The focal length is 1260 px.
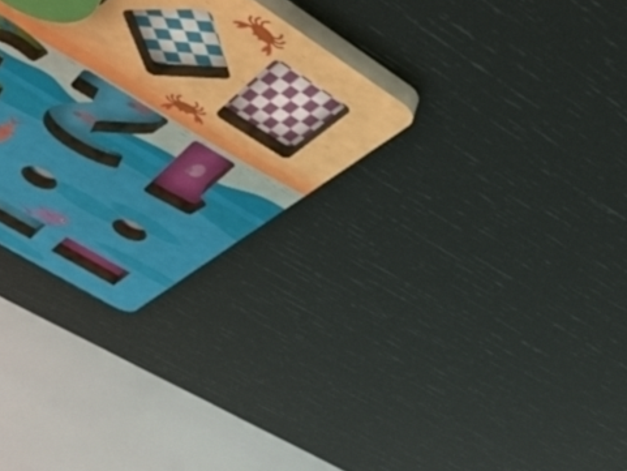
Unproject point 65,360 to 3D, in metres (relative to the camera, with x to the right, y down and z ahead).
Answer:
(-0.100, 0.050, 0.523)

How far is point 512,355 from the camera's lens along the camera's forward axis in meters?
0.42

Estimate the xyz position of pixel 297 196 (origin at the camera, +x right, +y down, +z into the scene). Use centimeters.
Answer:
(-0.4, -1.1, 37.0)

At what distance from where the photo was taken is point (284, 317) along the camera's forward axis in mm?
447

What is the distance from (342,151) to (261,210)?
4.6 centimetres

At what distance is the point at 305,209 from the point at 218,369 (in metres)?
0.13

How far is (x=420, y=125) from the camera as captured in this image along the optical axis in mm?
338

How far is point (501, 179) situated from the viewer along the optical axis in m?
0.35

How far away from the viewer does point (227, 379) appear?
19.70 inches

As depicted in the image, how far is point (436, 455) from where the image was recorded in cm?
50.5

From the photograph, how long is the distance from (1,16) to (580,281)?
18.2 cm

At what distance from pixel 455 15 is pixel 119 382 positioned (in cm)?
28.1

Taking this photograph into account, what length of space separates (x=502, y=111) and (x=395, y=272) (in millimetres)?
92

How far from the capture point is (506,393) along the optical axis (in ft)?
1.46

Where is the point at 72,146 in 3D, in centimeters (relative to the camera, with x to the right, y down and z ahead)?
(-7.2, -2.7, 38.5)

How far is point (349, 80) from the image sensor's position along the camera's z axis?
12.61 inches

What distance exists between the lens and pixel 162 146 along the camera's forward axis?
36.9 cm
